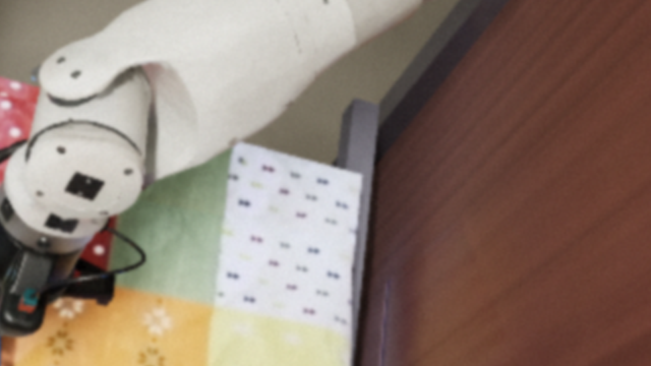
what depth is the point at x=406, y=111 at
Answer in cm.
Approximately 135.6 centimeters.

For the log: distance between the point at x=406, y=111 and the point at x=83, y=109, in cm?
Roughly 68.4 centimeters.

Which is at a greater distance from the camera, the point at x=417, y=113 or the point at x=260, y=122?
The point at x=417, y=113 sits farther back.

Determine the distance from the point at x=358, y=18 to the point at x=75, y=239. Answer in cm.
Around 25.0 centimeters.

